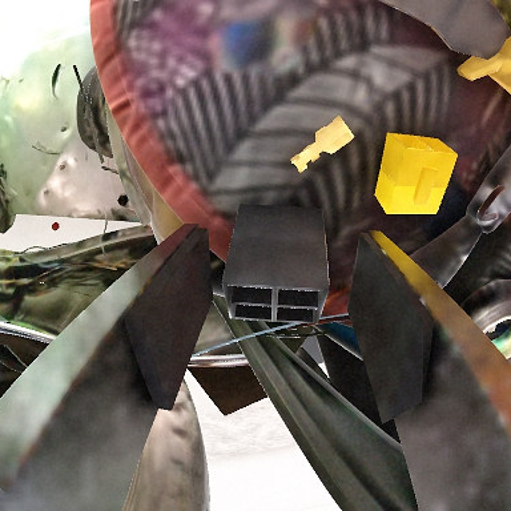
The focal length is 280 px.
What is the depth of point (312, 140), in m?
0.073
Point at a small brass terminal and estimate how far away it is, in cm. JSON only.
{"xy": [332, 140], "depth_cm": 7.3}
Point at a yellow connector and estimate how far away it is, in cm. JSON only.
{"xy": [417, 170], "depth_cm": 6.7}
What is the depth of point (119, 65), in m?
0.067
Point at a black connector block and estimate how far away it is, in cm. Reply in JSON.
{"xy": [282, 264], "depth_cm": 7.5}
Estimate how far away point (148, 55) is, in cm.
6.3
